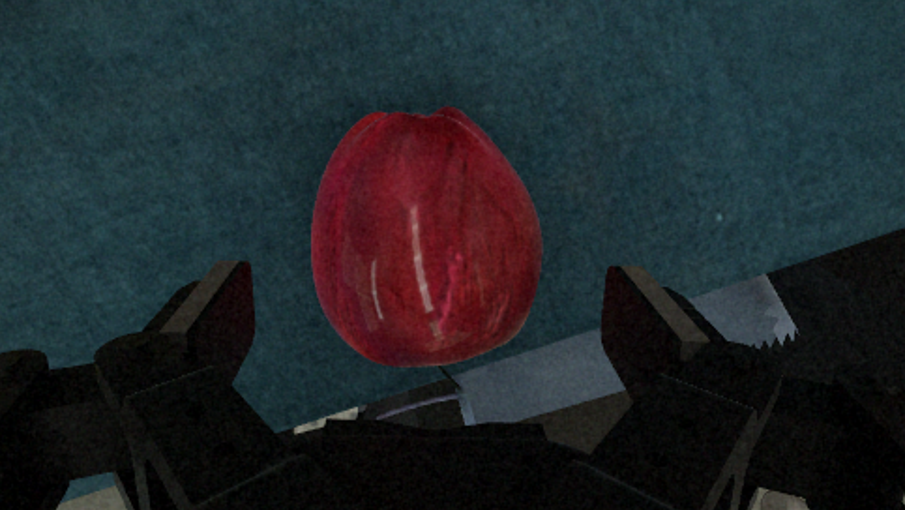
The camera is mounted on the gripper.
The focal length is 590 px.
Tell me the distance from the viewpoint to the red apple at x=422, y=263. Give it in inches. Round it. 7 in
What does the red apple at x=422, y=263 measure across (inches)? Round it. 3 in
